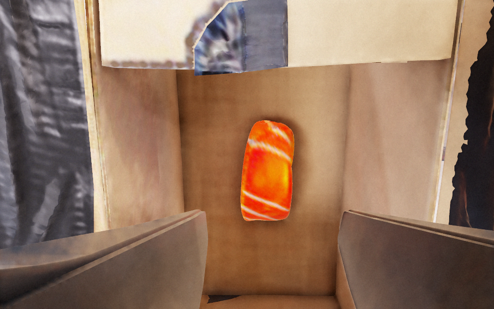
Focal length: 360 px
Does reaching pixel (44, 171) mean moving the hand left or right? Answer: left
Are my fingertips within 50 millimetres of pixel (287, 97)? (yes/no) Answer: no
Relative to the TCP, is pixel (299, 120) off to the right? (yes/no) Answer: yes
